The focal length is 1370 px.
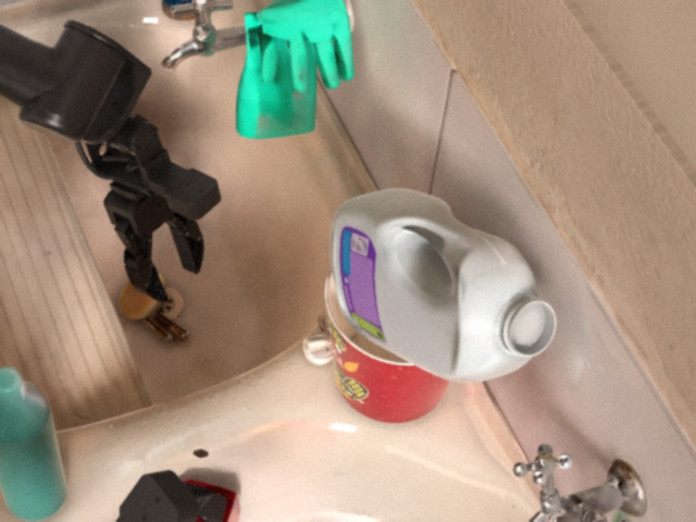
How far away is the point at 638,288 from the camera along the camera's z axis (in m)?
1.105

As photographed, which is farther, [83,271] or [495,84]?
[83,271]

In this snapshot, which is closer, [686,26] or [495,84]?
[686,26]

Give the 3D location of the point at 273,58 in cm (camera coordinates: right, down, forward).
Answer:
(-8.3, -22.5, 152.3)

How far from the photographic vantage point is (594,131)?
1098 millimetres

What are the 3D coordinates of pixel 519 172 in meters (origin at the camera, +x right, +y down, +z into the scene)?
(0.157, -0.081, 1.256)

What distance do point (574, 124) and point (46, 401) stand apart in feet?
1.788

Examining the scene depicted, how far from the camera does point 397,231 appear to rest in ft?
4.249

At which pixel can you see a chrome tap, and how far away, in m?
(619, 483), 1.206 m

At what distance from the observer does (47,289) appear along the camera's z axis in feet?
5.370

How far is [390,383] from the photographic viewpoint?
4.575 ft

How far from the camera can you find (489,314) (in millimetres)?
1183

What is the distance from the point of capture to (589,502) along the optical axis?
1.192 metres

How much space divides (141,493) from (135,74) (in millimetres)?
624

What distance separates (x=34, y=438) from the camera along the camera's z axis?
4.146ft

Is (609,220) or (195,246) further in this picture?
(195,246)

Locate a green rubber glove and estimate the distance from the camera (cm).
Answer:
[330,17], 152.9 cm

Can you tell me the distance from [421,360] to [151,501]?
330 millimetres

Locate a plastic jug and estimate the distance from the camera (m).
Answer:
(467, 299), 1.185 m

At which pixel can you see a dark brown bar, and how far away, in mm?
(158, 325), 1834 mm

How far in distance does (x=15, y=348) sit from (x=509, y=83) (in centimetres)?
67.7
